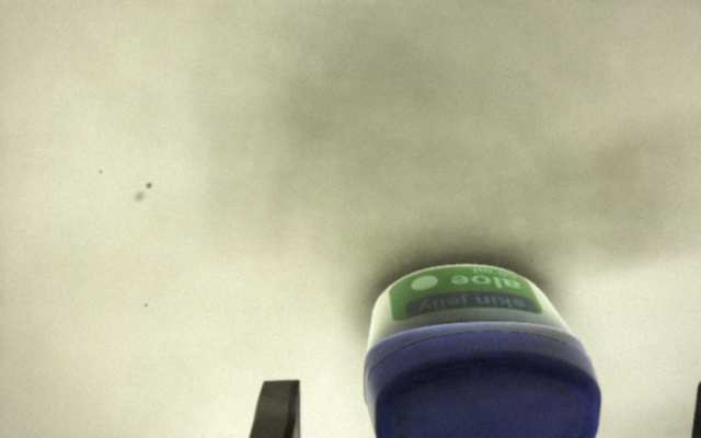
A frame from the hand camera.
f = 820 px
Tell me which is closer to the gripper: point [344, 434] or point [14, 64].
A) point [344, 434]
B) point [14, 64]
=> A
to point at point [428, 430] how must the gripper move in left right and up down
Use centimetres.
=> Left 1.0 cm, down 1.5 cm
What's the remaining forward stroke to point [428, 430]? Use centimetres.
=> 1.8 cm
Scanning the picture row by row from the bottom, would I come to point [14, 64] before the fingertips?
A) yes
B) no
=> B
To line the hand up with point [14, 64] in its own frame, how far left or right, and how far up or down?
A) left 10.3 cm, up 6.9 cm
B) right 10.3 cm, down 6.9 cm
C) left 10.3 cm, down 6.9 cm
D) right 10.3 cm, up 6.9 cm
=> A
